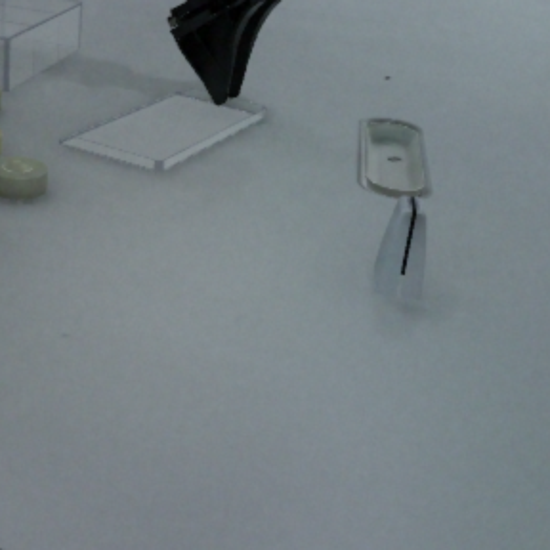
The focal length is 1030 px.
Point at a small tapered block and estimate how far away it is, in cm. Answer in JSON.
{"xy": [403, 260], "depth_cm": 67.9}
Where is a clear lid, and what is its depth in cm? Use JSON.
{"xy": [190, 128], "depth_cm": 95.9}
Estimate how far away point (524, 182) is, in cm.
92.3
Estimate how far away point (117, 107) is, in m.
1.003
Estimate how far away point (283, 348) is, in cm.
61.0
